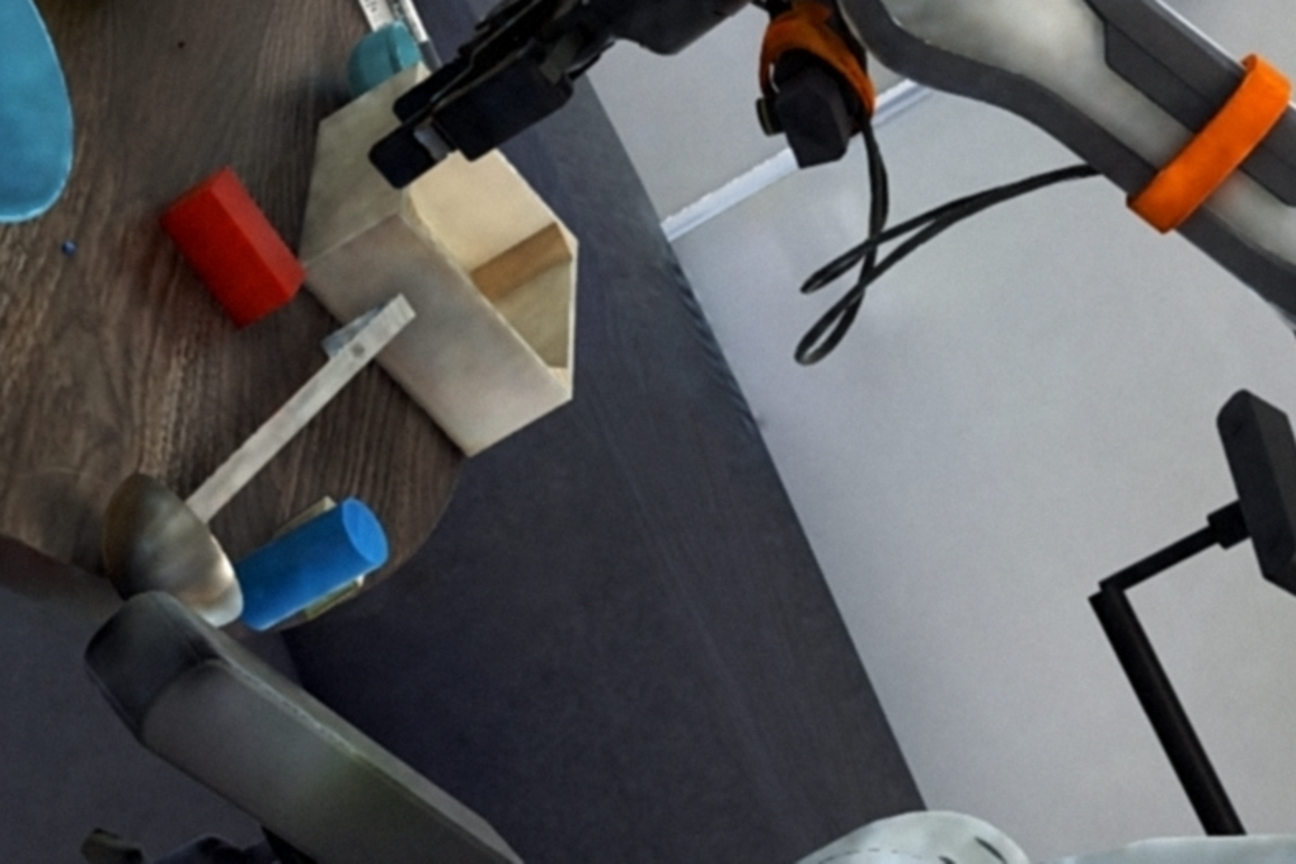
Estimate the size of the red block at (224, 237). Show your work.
Physical size ≈ 6.4 cm
Edge pixels: (189, 189), (276, 308)
Size in the image = √((276 − 189)² + (308 − 189)²) = 147 px
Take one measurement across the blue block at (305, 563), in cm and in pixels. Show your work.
Physical size ≈ 2.9 cm
Edge pixels: (288, 532), (323, 596)
Size in the image = √((323 − 288)² + (596 − 532)²) = 73 px
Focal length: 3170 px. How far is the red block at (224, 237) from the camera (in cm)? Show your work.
Depth = focal length × physical size ÷ size in the image = 3170 × 6.4 ÷ 147 = 138.0 cm
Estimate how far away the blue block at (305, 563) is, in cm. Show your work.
Depth = focal length × physical size ÷ size in the image = 3170 × 2.9 ÷ 73 = 125.9 cm
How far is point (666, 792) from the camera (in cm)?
250.2
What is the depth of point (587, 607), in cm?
253.5
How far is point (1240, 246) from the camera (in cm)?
114.4
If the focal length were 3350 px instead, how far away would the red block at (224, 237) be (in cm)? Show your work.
Depth = focal length × physical size ÷ size in the image = 3350 × 6.4 ÷ 147 = 145.9 cm
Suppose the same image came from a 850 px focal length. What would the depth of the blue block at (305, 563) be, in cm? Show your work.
Depth = focal length × physical size ÷ size in the image = 850 × 2.9 ÷ 73 = 33.8 cm
